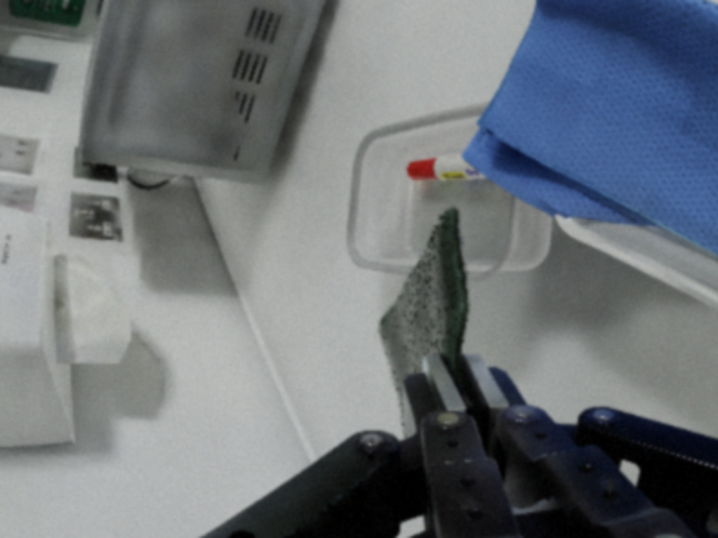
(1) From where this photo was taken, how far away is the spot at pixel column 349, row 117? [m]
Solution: 0.556
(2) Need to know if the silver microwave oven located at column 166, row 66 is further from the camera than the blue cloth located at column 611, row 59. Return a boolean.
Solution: true
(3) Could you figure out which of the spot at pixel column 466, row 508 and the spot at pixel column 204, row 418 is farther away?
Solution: spot at pixel column 204, row 418
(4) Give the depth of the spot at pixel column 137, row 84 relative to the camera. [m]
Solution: 0.547
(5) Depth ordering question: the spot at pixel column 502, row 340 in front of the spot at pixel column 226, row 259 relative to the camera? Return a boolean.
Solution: true
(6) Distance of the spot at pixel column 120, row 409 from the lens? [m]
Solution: 0.522
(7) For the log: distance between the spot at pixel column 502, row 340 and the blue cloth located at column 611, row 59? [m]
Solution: 0.198
